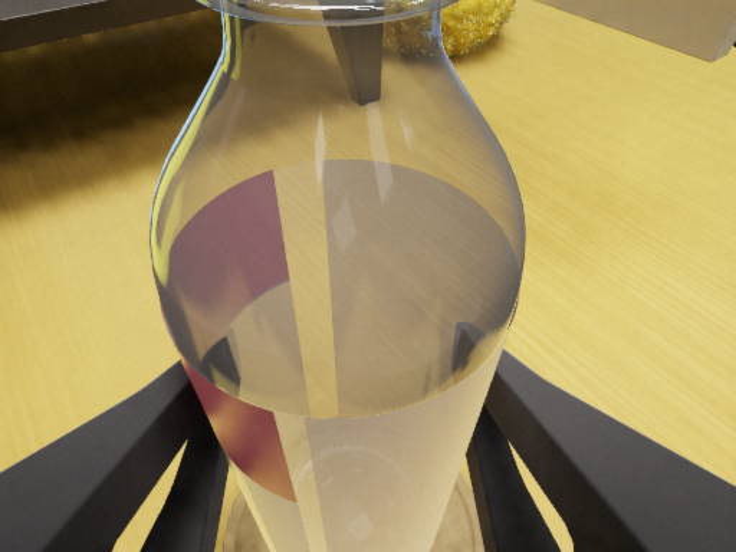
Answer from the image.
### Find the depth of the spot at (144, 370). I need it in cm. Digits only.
22.4

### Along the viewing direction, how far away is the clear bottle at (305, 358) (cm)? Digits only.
5.3

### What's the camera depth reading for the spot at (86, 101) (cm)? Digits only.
39.6

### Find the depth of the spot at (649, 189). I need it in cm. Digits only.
32.0

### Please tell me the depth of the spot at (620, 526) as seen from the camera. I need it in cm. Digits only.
5.1

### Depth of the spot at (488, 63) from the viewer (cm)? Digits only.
44.9

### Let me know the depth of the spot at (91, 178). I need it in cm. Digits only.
32.4

